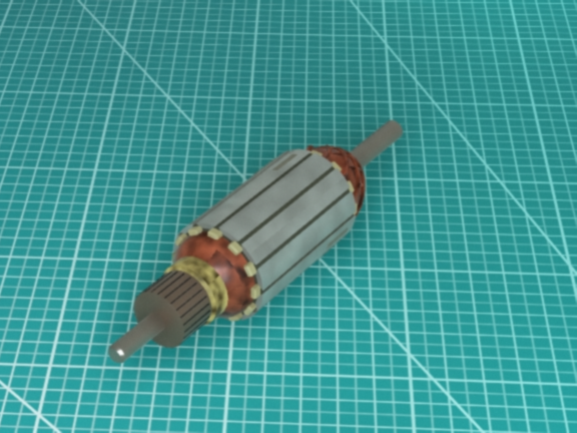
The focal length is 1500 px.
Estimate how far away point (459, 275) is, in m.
0.45
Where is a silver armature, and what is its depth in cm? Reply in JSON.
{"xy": [253, 251], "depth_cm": 41.3}
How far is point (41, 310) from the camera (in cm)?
43.6
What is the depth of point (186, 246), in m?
0.42
